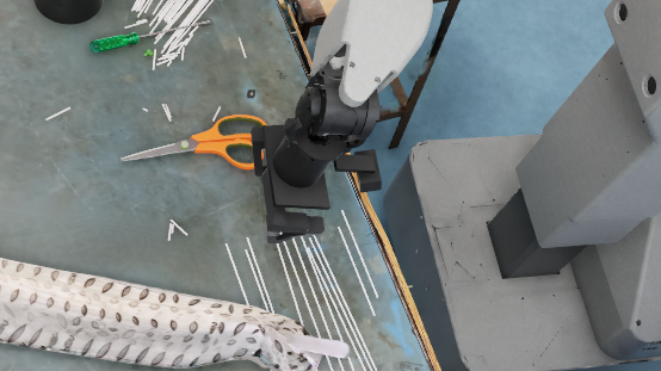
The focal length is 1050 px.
camera depth of the orange scissors at (209,143) = 1.36 metres
farther from viewpoint the point at (485,183) vs the point at (263,327) = the point at (485,183)
real distance the point at (173,175) to the orange scissors at (209,143) = 0.06 metres
camera depth of the point at (208,243) = 1.30 metres
sensor-to-point at (494,196) distance = 2.15 metres
camera depth of the point at (173,175) = 1.33 metres
